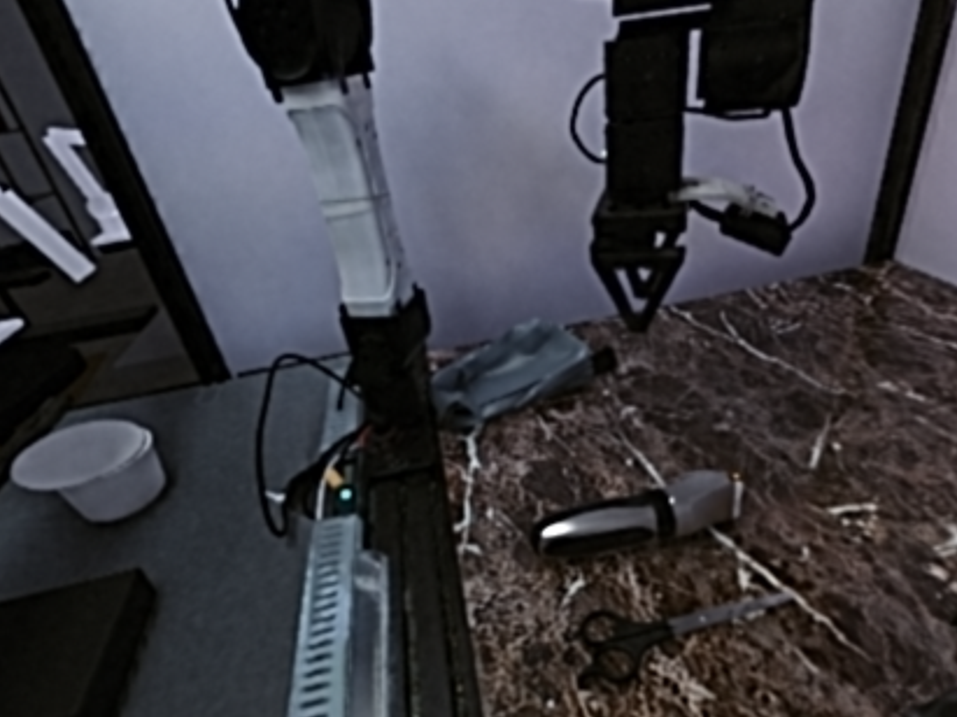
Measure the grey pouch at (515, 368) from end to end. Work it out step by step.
True size ≈ 19.0 cm
Endpoints: (432, 402), (581, 342)
Size in pixels = √((581 - 432)² + (402 - 342)²) = 161 px
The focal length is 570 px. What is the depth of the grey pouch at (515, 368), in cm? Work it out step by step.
Distance from the camera = focal length · true size / size in pixels = 570 · 19.0 / 161 = 67.3 cm
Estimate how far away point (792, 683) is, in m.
0.349
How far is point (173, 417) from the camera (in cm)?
72.0
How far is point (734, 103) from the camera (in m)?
0.372
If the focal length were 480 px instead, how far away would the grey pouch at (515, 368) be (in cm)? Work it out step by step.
Distance from the camera = focal length · true size / size in pixels = 480 · 19.0 / 161 = 56.6 cm
